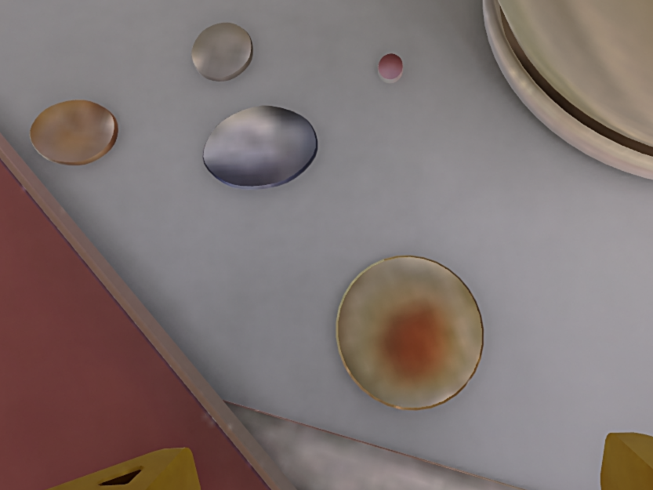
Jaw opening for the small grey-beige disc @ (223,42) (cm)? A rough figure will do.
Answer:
About 2 cm, judging by the image.
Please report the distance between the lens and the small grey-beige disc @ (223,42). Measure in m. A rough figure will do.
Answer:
Around 0.18 m.
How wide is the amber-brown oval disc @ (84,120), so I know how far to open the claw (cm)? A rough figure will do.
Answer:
Roughly 3 cm.
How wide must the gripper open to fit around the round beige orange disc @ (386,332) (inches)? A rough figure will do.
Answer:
I'd put it at 2 in.
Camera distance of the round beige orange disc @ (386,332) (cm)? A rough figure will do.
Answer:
I'd estimate 15 cm.
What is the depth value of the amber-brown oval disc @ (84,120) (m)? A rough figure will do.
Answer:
Roughly 0.17 m.
